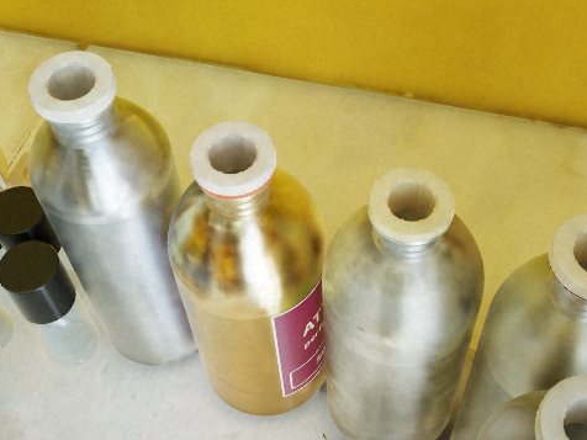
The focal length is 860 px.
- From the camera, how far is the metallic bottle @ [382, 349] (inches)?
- 14.4 inches
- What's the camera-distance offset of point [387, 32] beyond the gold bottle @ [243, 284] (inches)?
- 7.5 inches
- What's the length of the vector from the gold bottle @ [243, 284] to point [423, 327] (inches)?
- 3.1 inches
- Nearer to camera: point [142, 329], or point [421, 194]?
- point [421, 194]
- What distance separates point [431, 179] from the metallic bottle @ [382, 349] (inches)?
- 3.1 inches
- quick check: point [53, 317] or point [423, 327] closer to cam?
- point [423, 327]
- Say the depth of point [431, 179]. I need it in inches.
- 13.3 inches
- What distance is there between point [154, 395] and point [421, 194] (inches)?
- 9.4 inches
